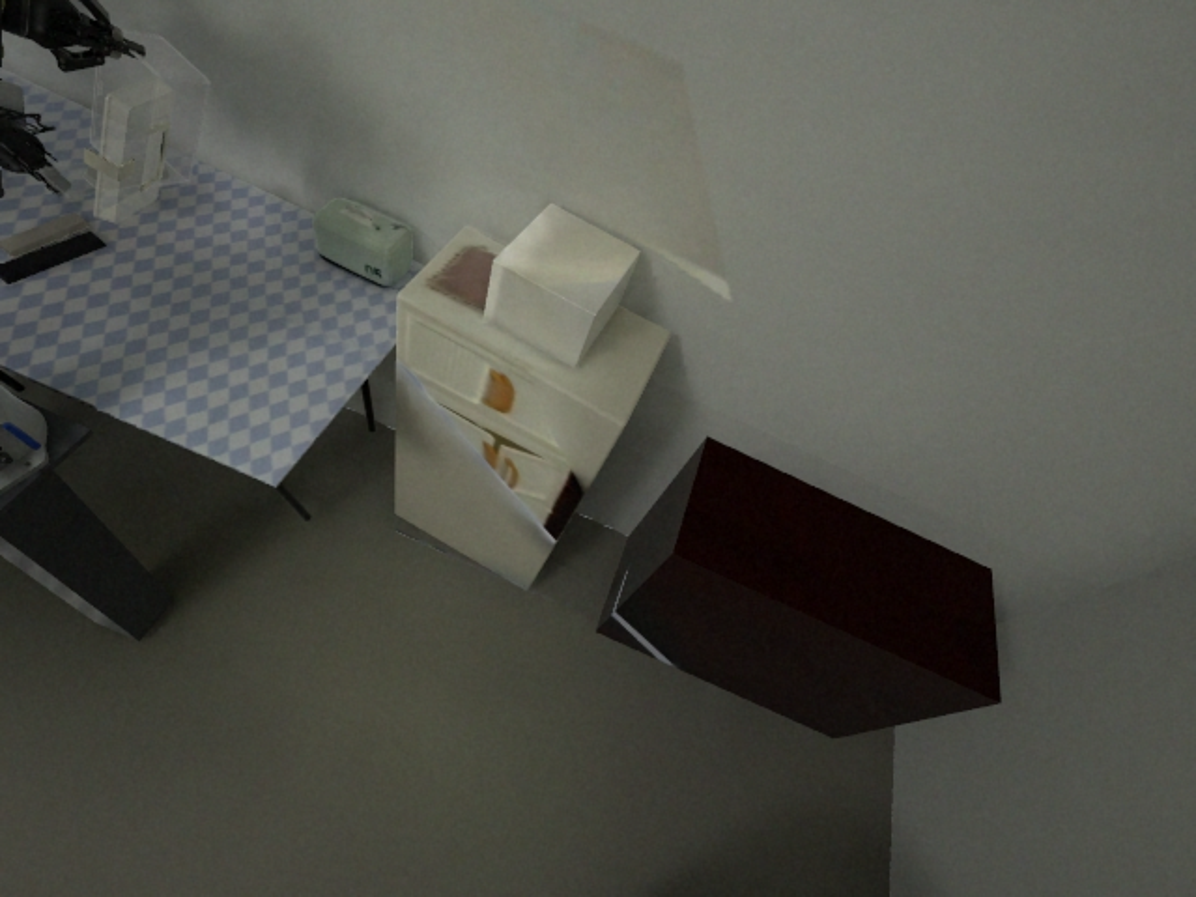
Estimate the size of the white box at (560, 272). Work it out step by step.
Actual size ≈ 24.5 cm
Edges: (523, 341), (588, 223)
Size in the image = √((588 − 523)² + (341 − 223)²) = 135 px
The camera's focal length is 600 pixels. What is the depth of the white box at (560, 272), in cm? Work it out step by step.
Depth = focal length × actual size / size in the image = 600 × 24.5 / 135 = 108.9 cm
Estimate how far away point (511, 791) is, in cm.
149.2
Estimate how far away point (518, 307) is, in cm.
103.5
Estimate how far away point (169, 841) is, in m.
1.272
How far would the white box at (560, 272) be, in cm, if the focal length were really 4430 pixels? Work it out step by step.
Depth = focal length × actual size / size in the image = 4430 × 24.5 / 135 = 804.0 cm
